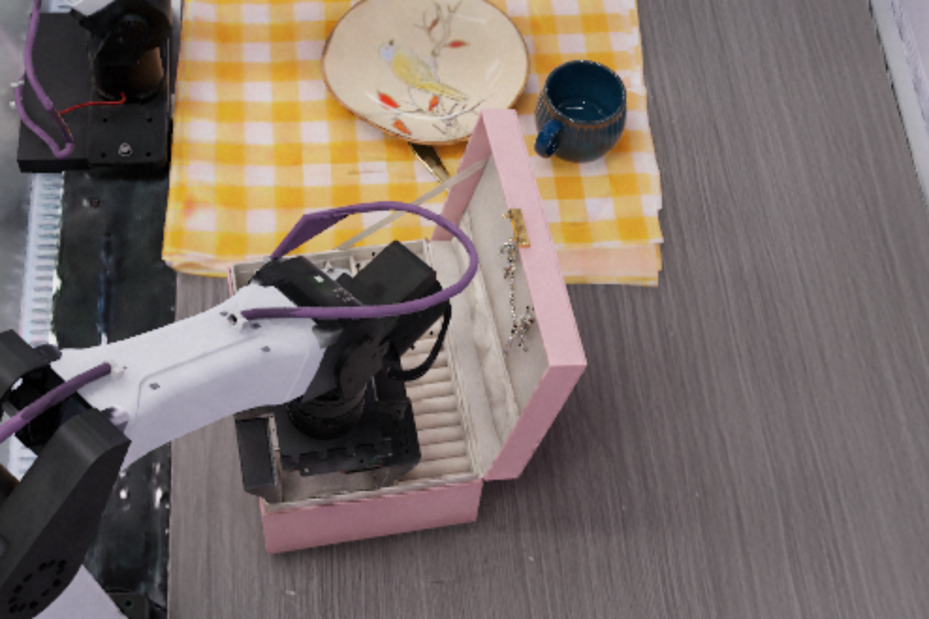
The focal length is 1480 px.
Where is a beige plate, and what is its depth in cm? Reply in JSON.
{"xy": [369, 63], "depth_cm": 144.5}
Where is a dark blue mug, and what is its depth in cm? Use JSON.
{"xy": [589, 110], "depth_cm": 142.9}
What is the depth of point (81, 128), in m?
1.374
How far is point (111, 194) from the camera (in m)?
1.360
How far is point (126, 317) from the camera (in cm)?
129.5
